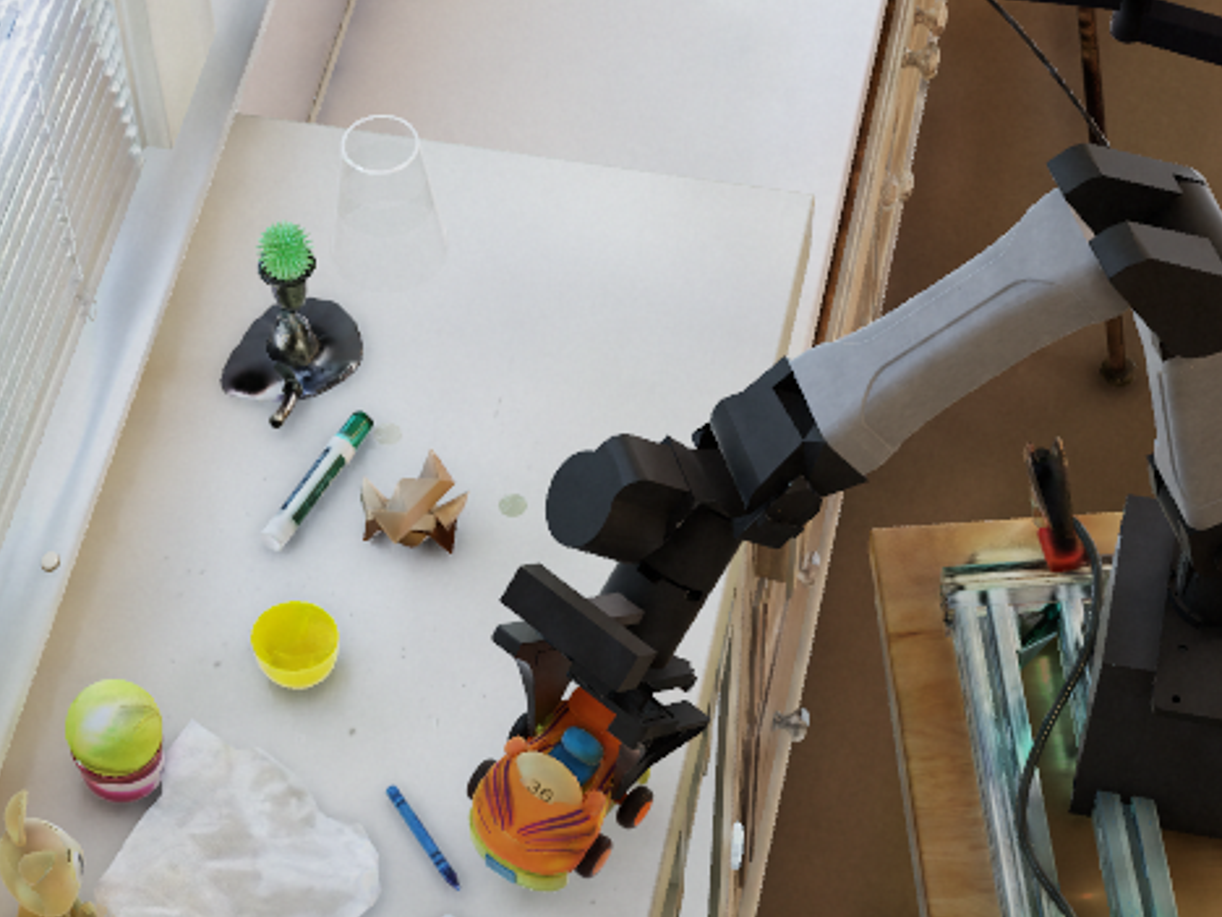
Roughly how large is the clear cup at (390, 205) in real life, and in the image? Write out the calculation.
Real size ≈ 12.8 cm
Edges: (390, 114), (390, 291)
Apparent size = 291 − 114 = 177 px
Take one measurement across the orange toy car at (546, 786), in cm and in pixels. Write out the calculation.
Real size ≈ 8.8 cm
Edges: (504, 751), (613, 842)
Apparent size = √((613 − 504)² + (842 − 751)²) = 142 px
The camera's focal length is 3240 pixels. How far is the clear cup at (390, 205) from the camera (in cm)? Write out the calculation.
Distance = focal length × real size / apparent size = 3240 × 12.8 / 177 = 234.3 cm
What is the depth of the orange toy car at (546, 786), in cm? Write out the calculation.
Distance = focal length × real size / apparent size = 3240 × 8.8 / 142 = 200.8 cm
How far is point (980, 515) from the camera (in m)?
3.504
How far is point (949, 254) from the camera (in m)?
3.705
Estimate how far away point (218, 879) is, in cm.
202.8
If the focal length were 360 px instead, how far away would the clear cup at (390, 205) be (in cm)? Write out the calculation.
Distance = focal length × real size / apparent size = 360 × 12.8 / 177 = 26.0 cm
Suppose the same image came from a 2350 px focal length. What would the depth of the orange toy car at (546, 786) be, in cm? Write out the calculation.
Distance = focal length × real size / apparent size = 2350 × 8.8 / 142 = 145.6 cm
